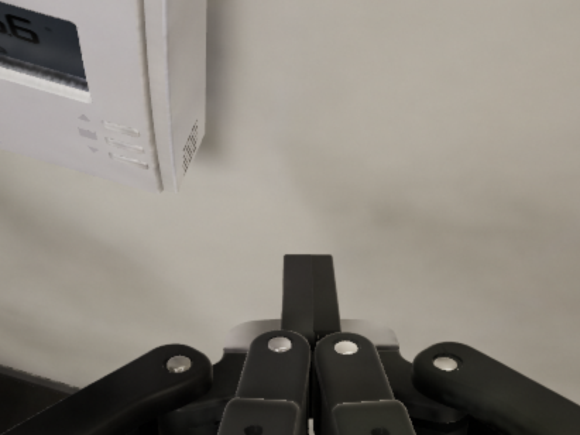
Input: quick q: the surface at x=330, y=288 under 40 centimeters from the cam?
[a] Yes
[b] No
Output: [a]
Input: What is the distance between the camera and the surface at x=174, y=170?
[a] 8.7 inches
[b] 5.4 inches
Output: [a]
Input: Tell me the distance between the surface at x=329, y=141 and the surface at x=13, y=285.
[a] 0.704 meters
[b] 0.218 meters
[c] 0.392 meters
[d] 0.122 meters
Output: [c]
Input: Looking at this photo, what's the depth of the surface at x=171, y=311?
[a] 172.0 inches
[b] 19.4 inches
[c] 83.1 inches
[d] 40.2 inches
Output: [b]
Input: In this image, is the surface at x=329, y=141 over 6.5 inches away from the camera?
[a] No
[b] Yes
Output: [b]
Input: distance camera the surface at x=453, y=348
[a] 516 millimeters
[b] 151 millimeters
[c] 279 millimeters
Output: [b]
